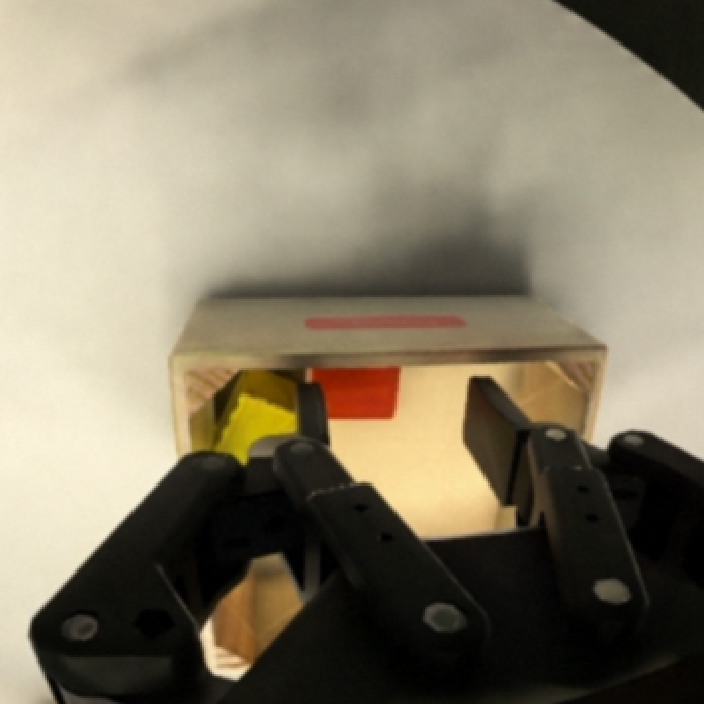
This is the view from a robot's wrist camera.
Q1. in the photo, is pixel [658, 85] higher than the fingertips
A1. Yes.

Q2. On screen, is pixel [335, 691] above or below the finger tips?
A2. Below.

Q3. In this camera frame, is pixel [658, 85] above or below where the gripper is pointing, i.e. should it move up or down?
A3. Up.

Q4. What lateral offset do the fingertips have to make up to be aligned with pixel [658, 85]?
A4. Right: 0.123 meters.

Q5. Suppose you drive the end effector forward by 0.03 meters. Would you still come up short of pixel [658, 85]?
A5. Yes.

